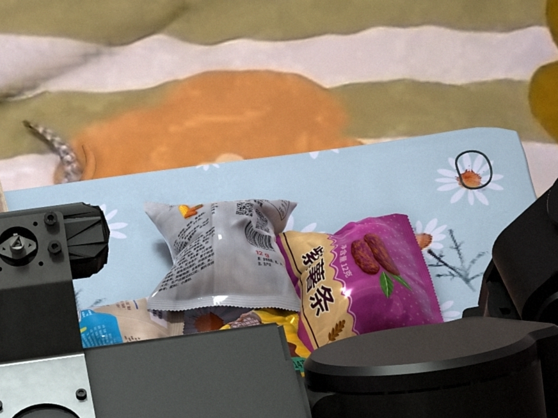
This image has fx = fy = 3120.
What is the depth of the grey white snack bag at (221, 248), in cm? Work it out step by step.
True size ≈ 7.7 cm
Edges: (220, 201), (223, 305)
Size in the image = √((223 − 220)² + (305 − 201)²) = 104 px
Depth = focal length × true size ÷ size in the image = 3120 × 7.7 ÷ 104 = 231.0 cm
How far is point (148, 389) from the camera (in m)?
1.56
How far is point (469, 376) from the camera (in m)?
1.55
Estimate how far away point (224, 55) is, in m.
2.77
